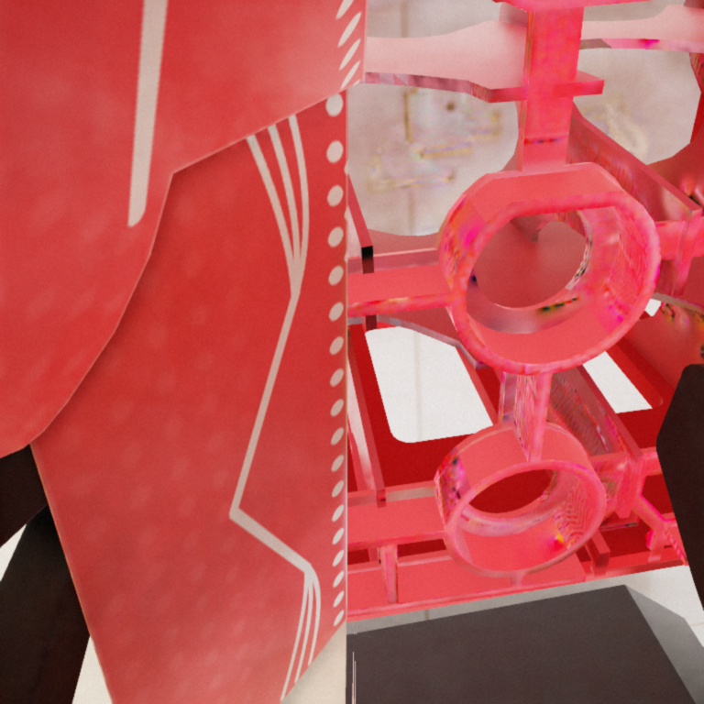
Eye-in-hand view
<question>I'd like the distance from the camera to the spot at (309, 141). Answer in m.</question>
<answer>0.078</answer>
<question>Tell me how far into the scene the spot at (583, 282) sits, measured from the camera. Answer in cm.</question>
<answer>13.6</answer>
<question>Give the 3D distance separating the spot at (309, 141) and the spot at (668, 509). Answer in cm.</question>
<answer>18.4</answer>
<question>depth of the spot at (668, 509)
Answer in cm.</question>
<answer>20.4</answer>
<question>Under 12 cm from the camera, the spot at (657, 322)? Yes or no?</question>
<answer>no</answer>
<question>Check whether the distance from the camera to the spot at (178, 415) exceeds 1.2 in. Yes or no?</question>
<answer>yes</answer>
